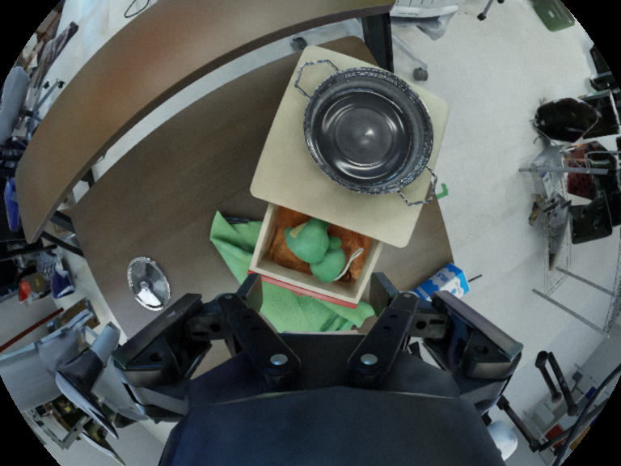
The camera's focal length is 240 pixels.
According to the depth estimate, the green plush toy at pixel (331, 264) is 217 mm from the camera.
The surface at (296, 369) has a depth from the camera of 56 mm.
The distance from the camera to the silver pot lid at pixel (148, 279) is 322 mm.
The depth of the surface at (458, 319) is 81 mm.
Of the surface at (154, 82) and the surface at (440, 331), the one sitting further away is the surface at (154, 82).
